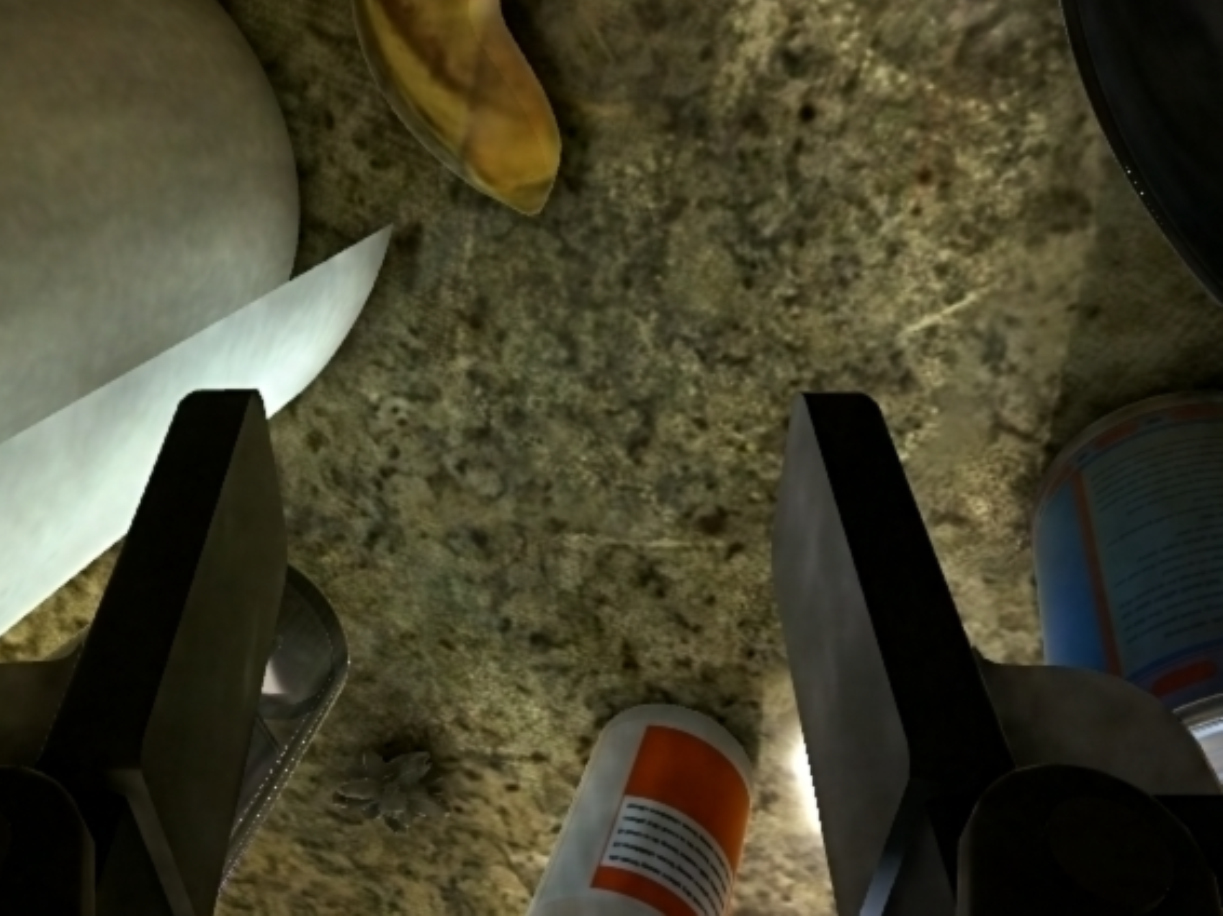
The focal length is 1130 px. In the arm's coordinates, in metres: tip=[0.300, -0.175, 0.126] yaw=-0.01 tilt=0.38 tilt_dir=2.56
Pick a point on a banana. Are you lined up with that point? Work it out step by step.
Banana: at (465, 96)
Going straight down, the gripper lands at: (787, 92)
Gap right in the picture ≈ -0.068 m
Gap up in the picture ≈ 0.000 m
Picture right, in the arm's axes = (cos(yaw), sin(yaw)) = (cos(-0.01), sin(-0.01)) = (1.000, -0.010)
Picture up, in the arm's axes = (-sin(yaw), cos(yaw)) = (0.010, 1.000)
Move = gap right × picture right + gap up × picture up = -0.068 × (1.000, -0.010) + 0.000 × (0.010, 1.000) = (-0.068, 0.001) m
Target = tip + move = (0.300, -0.175) + (-0.068, 0.001) = (0.232, -0.174) m
Length of the move = √((-0.068)² + 0.001²) = 0.068 m
Lined up (within 0.02 m)? 0.068 ≥ 0.02, so no
